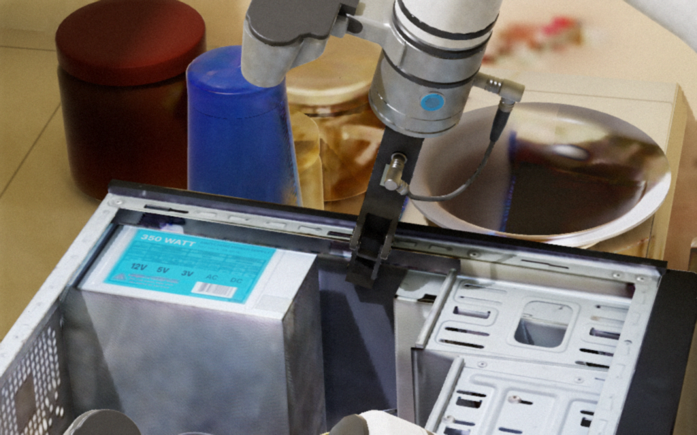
The range from the camera to the surface at 107,87 is 1.64 m.
The distance between the lens and the surface at 399,238 is 1.33 m.
Straight-line distance, the surface at 209,213 to the surface at 107,87: 0.31 m.
The z-distance from the camera to the surface at 209,213 is 1.36 m.
The camera sees the surface at 101,334 at a depth of 1.33 m.
The distance between the lens and the surface at 256,8 is 1.18 m.
Measured from the camera, the surface at 118,52 is 1.64 m away.
